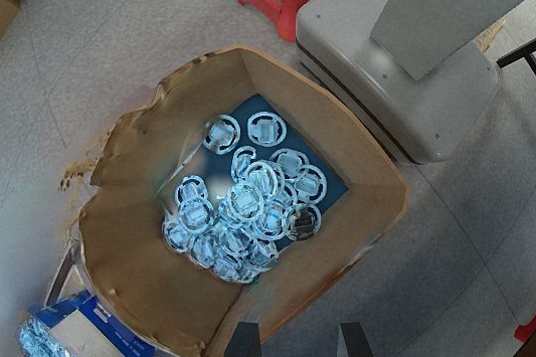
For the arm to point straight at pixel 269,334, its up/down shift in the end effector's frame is 214 millimetres down.
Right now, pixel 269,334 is 353 millimetres from the gripper tips.
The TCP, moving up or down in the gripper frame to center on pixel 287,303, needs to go 180 millimetres down.
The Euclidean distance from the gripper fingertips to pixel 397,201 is 353 millimetres.
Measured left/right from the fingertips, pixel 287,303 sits 27 millimetres left.
